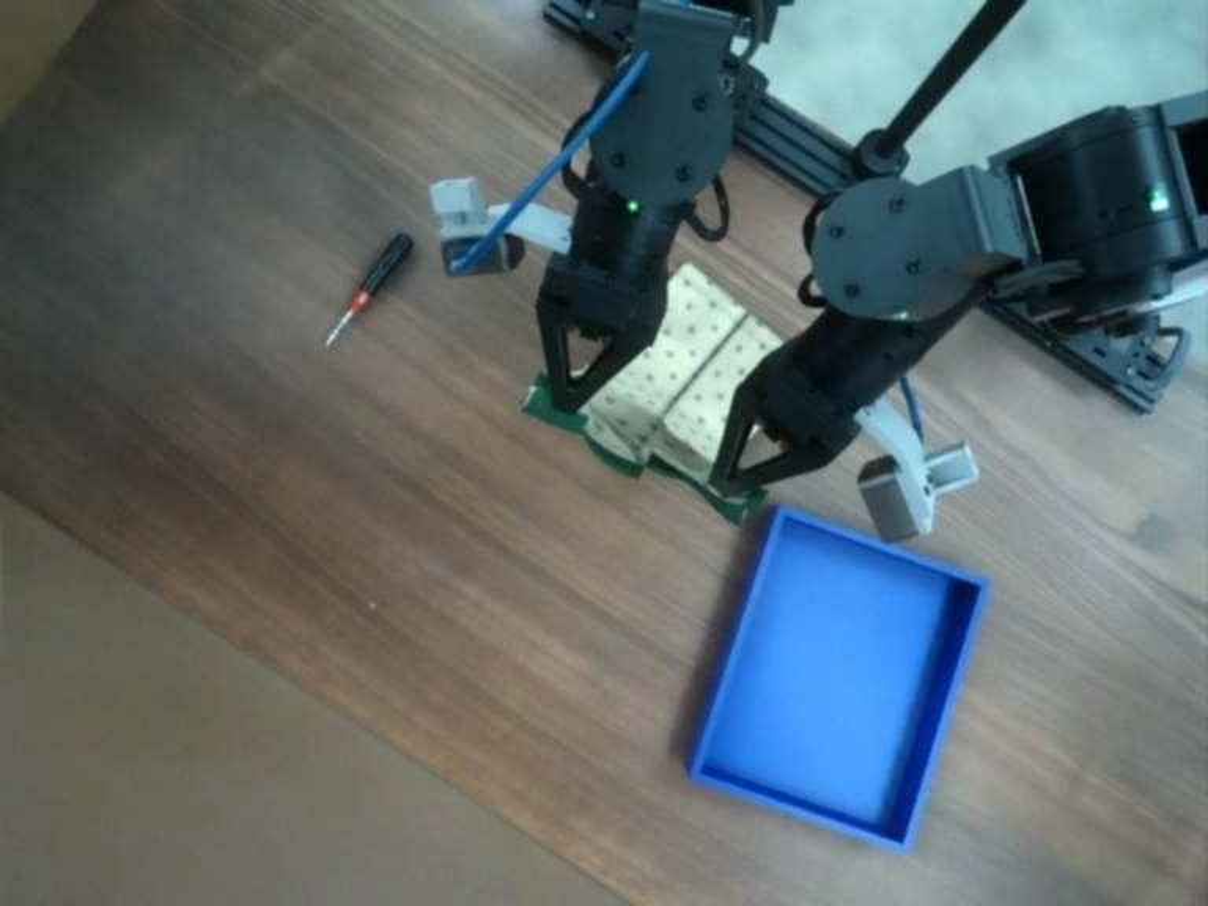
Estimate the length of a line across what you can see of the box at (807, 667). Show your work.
Actual size ≈ 23.8 cm
Edges: (723, 639), (949, 715)
Size in the image = √((949 − 723)² + (715 − 639)²) = 238 px
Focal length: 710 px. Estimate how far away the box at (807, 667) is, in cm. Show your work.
Depth = focal length × actual size / size in the image = 710 × 23.8 / 238 = 71.0 cm
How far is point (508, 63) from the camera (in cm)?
77.7
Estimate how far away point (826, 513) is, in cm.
75.8
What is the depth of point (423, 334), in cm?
75.0
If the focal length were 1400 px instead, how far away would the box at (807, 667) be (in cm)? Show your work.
Depth = focal length × actual size / size in the image = 1400 × 23.8 / 238 = 140.0 cm
